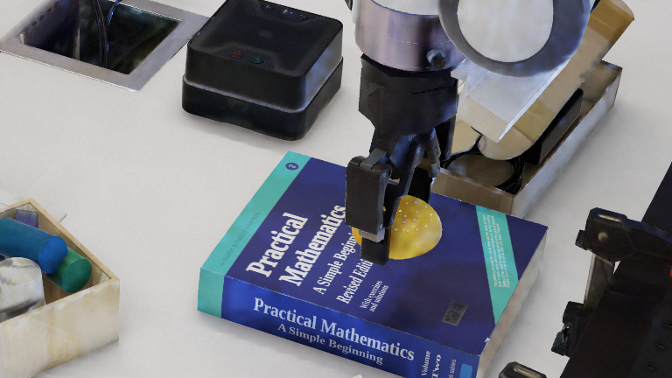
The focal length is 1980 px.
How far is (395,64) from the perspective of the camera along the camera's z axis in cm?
141.9

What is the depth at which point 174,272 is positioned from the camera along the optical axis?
65.34 inches

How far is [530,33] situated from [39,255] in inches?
18.20

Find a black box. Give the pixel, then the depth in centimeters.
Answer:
(300,57), 182.3 centimeters

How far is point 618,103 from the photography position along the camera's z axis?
1933 millimetres

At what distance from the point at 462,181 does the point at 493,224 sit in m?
0.073

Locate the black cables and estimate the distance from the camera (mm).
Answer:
[93, 4], 2008 mm

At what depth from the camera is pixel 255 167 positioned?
1.794 m

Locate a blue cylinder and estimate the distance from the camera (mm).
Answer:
(25, 242), 1541 mm

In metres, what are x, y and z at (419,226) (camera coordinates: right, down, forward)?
(0.064, 0.029, 1.527)

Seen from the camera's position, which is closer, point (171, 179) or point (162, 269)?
point (162, 269)

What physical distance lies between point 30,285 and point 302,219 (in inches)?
9.95

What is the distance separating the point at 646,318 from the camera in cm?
142.1

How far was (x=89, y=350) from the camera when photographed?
61.59 inches

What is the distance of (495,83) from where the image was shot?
4.618 ft

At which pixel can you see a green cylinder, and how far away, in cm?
(78, 267), 155.3 cm

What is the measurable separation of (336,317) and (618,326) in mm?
256

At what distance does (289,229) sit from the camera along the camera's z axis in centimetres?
164.1

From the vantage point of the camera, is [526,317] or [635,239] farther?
[526,317]

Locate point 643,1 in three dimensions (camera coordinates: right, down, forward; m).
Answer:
(0.327, -0.199, 2.104)

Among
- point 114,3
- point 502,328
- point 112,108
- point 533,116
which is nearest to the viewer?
point 502,328
